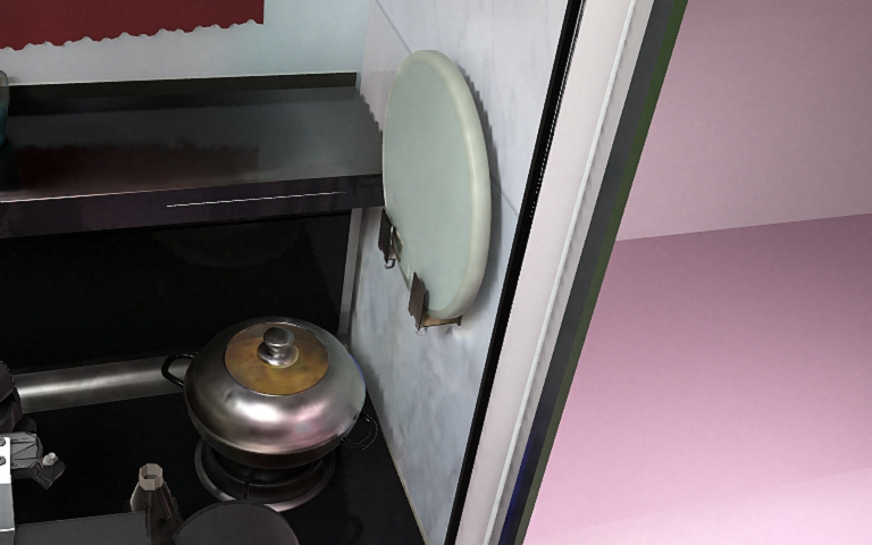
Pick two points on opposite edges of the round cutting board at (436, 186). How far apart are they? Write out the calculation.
True span: about 32.4 cm
Edge pixels: (428, 50), (444, 318)
Apparent span = sqrt((444 - 428)^2 + (318 - 50)^2) = 268 px
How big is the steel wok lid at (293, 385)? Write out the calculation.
True span: about 27.2 cm
Edge pixels: (183, 385), (365, 385)
Apparent span = 365 - 183 = 182 px
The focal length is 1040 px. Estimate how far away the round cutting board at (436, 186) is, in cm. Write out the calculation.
Distance = focal length * true span / apparent span = 1040 * 32.4 / 268 = 125.7 cm
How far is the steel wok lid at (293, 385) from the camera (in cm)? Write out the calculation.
Distance = focal length * true span / apparent span = 1040 * 27.2 / 182 = 155.4 cm
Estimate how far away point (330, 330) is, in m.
1.85
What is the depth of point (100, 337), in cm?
168.5
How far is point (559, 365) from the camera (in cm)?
128.8
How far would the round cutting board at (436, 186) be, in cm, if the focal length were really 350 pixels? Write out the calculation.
Distance = focal length * true span / apparent span = 350 * 32.4 / 268 = 42.3 cm
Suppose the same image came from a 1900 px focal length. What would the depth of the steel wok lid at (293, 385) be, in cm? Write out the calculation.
Distance = focal length * true span / apparent span = 1900 * 27.2 / 182 = 284.0 cm
